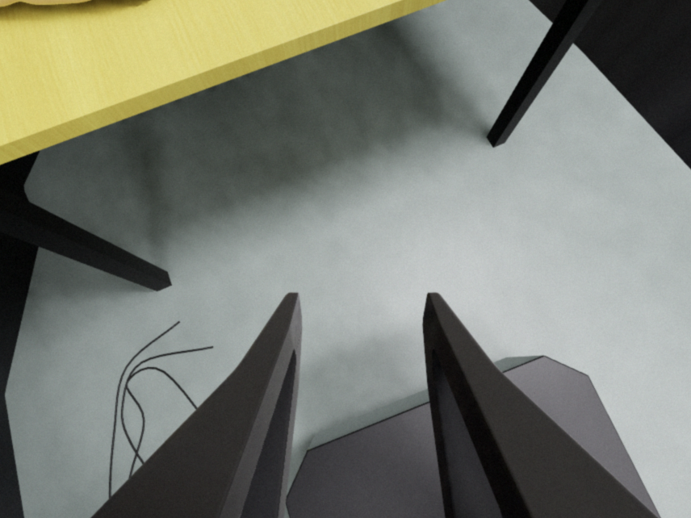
Q1. How far must the jaws travel forward to reach the level of the surface at (210,77)?
A1. ~36.0 centimeters.

Q2. Relative to the gripper, is the surface at (210,77) on the left? True or false?
A2. True.

